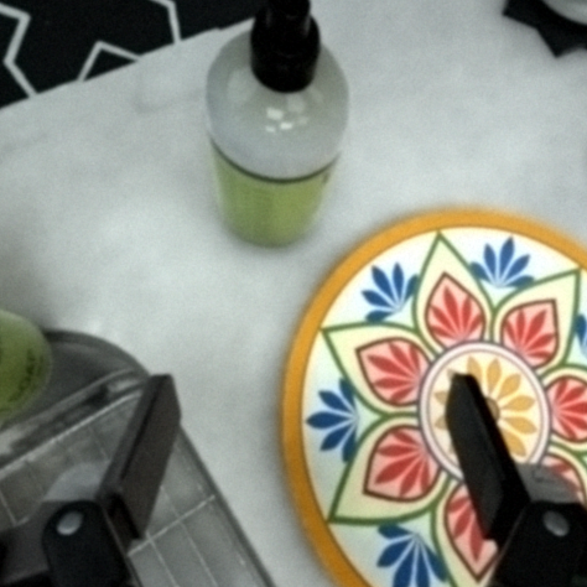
**What's the distance to the soap pump bottle at column 252, row 129 from the camera position, in centimetres?**
17

**camera to the black star-shaped slab at column 518, row 5 distance pls
(Unit: centimetres)**
35

**The spot at pixel column 113, row 74 is how far from the camera, in centimetres?**
30

**In the actual world, the soap pump bottle at column 252, row 129 is how far from the spot at pixel column 110, row 386, in centimetres?**
40

**I want the one farther from the camera, the spot at pixel column 110, row 386 or the spot at pixel column 414, row 88.**
spot at pixel column 110, row 386

**Depth order question: does the spot at pixel column 567, row 415 come after the spot at pixel column 583, row 86 going away from the camera?**
no

**Range to the spot at pixel column 108, row 230, in centimetres?**
27

